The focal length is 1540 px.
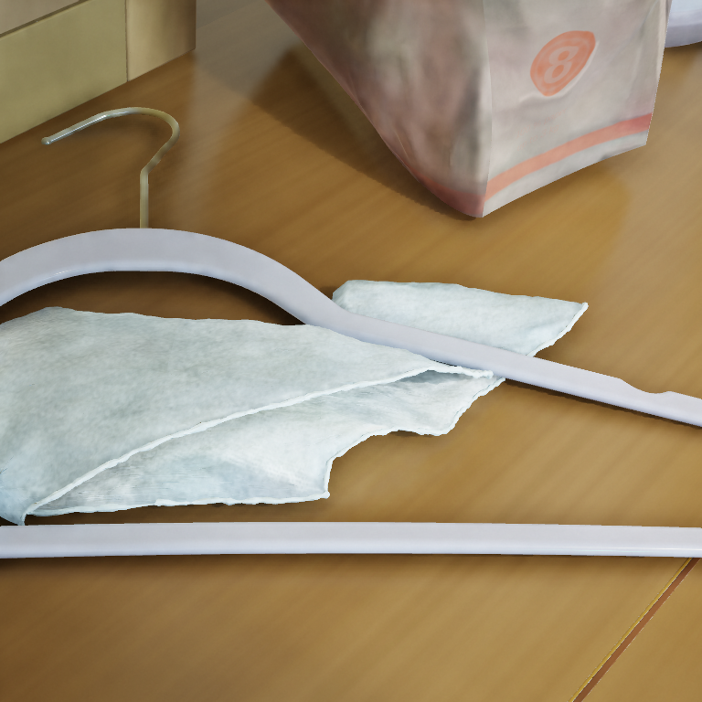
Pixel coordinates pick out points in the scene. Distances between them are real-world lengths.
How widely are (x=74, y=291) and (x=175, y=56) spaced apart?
16.4 centimetres

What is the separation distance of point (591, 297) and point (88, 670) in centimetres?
24.3

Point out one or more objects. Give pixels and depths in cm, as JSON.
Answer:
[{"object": "white hanger", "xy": [175, 250], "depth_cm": 52.8}, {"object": "pale blue cloth", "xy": [145, 439], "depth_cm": 44.0}]

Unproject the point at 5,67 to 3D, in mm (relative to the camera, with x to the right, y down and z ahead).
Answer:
(-128, -105, 570)

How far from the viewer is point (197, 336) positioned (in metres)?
0.47

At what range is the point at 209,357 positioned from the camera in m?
0.46

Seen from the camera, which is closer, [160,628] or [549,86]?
[160,628]

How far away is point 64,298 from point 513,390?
0.15 meters

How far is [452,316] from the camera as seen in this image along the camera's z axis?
1.713 ft

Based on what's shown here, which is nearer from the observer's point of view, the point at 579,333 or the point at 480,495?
the point at 480,495

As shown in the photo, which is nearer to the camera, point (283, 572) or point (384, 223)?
point (283, 572)

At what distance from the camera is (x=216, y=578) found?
0.43 meters

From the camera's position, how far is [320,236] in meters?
0.57

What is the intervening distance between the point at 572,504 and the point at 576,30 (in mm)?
188

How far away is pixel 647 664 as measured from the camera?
42.7 centimetres

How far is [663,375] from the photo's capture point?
527 mm

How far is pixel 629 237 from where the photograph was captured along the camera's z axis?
0.59m

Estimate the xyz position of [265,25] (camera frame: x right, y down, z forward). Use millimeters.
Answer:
(-38, -145, 686)
